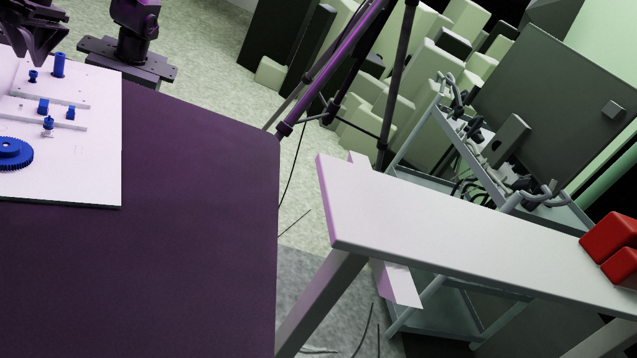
Relative to the blue cylinder at 58,71, pixel 352,25 is further back by 0.513 m.
The vector from the stand at 367,16 to pixel 397,66 has a length of 0.235 m.
Looking at pixel 397,66 and the stand at 367,16, what sits nearer the lens is the stand at 367,16.
From the camera's viewpoint, the closer of pixel 58,97 and pixel 70,39 is pixel 58,97.
The camera is separated from pixel 471,284 by 1.473 m.
From where the picture was taken, pixel 114,128 is about 0.698 m away.
In camera coordinates, pixel 618,278 has a depth of 0.970 m.
